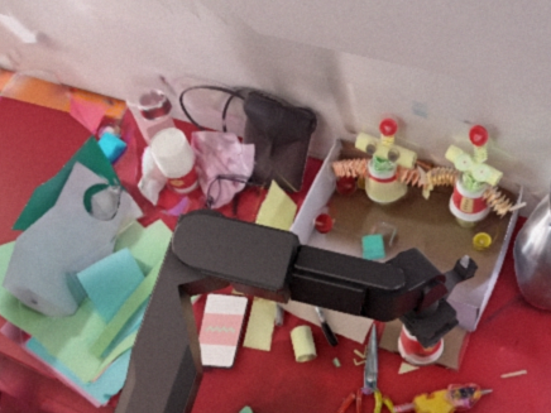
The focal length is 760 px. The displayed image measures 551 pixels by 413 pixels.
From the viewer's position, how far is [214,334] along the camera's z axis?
1.383 metres

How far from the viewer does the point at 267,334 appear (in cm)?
137.0

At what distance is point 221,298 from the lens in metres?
1.423

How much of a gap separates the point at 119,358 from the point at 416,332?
0.570 m

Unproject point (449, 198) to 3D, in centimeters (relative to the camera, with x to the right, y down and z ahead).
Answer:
(33.3, -1.5, 145.6)

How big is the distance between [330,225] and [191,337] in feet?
1.597

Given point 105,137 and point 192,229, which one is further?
point 105,137

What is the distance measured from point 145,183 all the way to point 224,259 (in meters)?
0.599

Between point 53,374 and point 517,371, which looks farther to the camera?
point 53,374

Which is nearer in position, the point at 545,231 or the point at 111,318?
the point at 545,231

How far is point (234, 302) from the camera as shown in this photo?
1.413 meters

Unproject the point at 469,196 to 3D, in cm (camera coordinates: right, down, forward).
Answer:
(33.9, -1.8, 132.6)

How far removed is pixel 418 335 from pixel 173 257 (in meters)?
0.381

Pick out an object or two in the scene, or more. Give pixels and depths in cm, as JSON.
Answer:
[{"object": "black shoulder bag", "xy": [268, 155], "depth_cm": 151.7}, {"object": "orange paper sheet", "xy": [57, 99], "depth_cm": 182.7}, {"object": "yellow paper roll", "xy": [297, 336], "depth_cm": 132.2}]

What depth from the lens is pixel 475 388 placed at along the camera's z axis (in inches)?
48.18

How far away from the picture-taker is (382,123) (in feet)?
4.413

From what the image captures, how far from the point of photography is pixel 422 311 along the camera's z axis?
1103mm

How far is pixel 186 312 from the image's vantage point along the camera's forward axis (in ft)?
3.476
